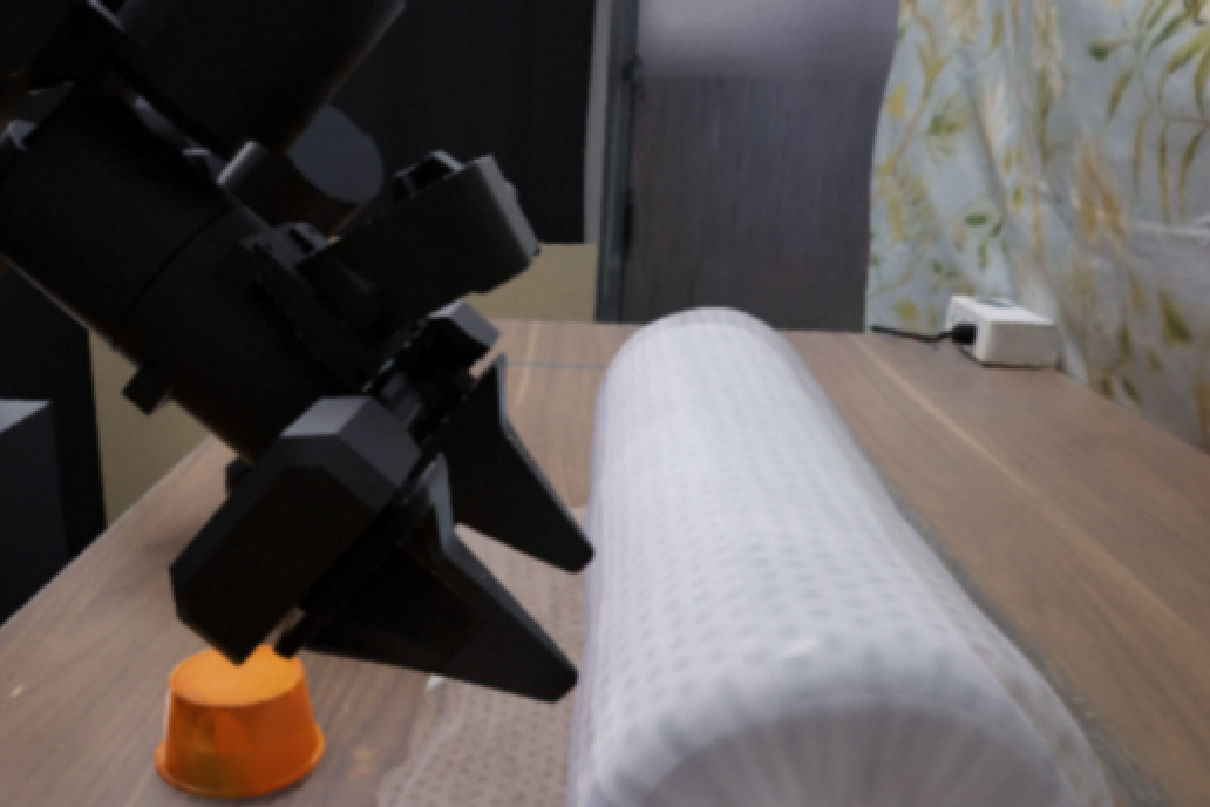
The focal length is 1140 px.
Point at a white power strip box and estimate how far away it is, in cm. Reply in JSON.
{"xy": [986, 329], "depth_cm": 110.3}
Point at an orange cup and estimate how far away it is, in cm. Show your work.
Pixel: (207, 714)
Edge pixels: (164, 721), (313, 721)
Apparent size = 313 - 164 = 149 px
Real size ≈ 5.3 cm
Distance from the camera = focal length · real size / apparent size = 1140 · 5.3 / 149 = 40.6 cm
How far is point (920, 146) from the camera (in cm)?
131.4
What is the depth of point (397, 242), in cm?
29.9
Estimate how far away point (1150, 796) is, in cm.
41.9
